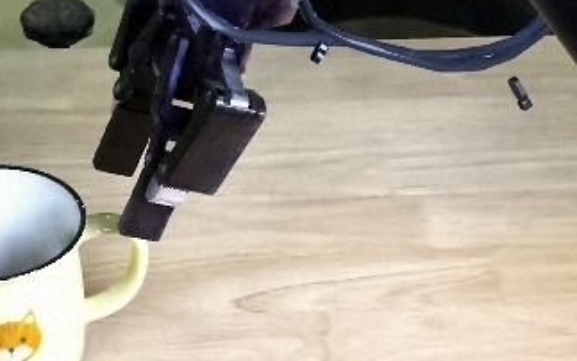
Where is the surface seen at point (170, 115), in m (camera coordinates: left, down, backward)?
(0.055, -0.030, -0.895)

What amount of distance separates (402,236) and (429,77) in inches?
6.59

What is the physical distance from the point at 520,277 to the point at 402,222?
79mm

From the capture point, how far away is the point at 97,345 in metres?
0.994

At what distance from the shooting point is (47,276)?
92.0 centimetres

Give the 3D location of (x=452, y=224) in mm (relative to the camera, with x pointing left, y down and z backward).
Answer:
(-92, 24, -1080)

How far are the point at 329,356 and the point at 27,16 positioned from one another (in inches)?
44.94

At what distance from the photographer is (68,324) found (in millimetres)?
946

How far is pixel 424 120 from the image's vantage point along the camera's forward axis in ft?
3.825

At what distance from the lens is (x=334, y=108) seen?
1.177m

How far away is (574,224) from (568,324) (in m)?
0.089

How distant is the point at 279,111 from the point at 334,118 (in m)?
0.035

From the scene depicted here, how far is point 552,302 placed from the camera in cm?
102.4

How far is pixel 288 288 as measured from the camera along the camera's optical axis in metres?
1.033

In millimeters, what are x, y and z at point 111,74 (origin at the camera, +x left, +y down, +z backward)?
(111, -67, -1208)

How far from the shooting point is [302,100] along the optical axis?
1184 mm

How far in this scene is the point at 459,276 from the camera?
1.042 m

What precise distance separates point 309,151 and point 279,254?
102mm
